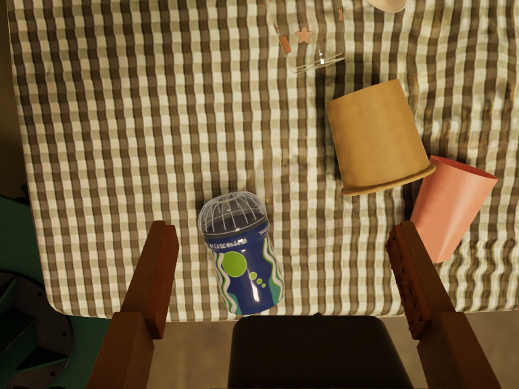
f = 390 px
The brown paper cup located at (365, 148): nearer than 0.097 metres to the end effector's fingertips? Reply YES or NO. Answer: NO
Tell me the gap between the fingertips and the spot at pixel (378, 2). Answer: 0.340 metres
Where is the spot at pixel (381, 104) left-right relative to the gripper fingers, and how far? Answer: right by 0.098 metres
Q: how far are the fingertips from the spot at pixel (342, 142)? Answer: 0.248 metres
